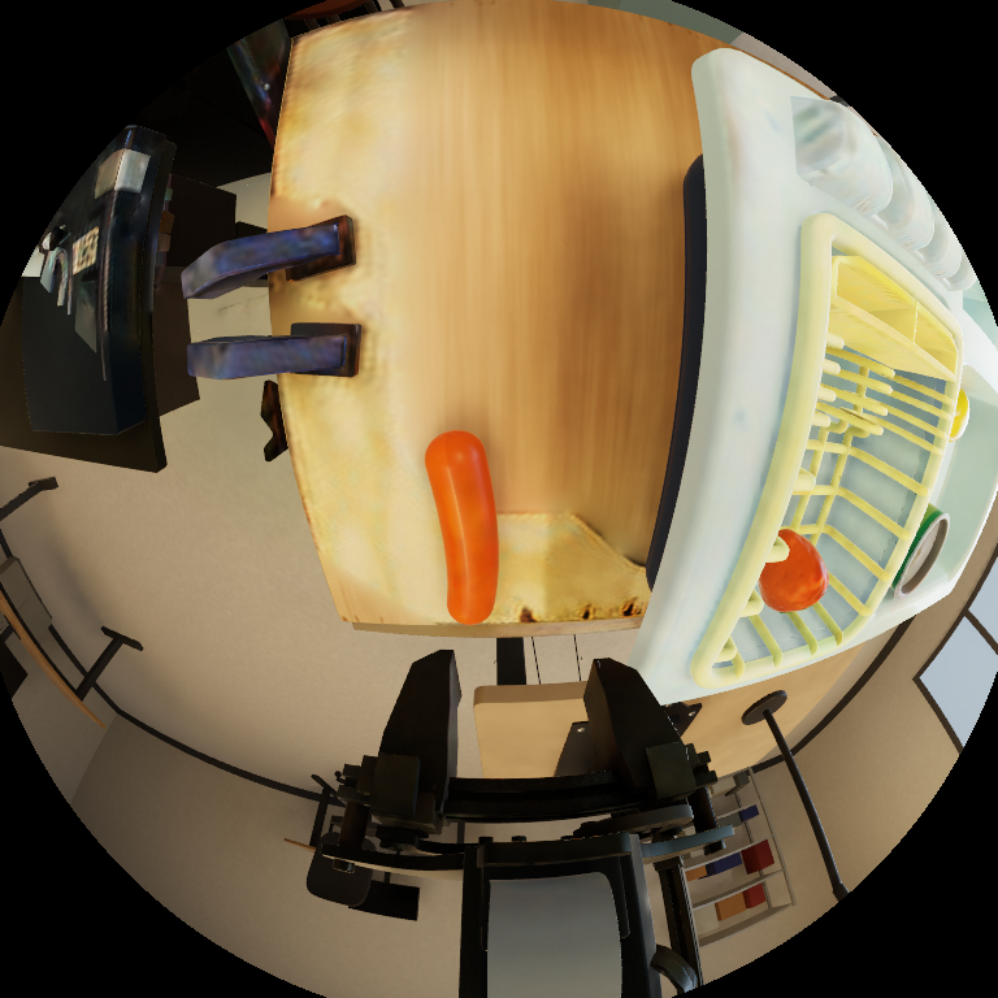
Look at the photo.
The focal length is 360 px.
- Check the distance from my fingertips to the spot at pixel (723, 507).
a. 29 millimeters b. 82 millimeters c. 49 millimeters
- b. 82 millimeters
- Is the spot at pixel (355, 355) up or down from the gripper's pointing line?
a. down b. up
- b. up
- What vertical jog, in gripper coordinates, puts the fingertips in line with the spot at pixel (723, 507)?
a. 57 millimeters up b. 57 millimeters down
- a. 57 millimeters up
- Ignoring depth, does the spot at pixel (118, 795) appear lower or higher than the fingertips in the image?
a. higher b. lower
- b. lower
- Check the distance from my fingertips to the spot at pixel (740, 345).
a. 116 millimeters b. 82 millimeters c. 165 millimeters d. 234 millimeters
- a. 116 millimeters
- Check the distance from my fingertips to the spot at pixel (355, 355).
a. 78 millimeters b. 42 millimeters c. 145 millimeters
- c. 145 millimeters
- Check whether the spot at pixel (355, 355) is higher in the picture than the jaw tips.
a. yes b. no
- a. yes
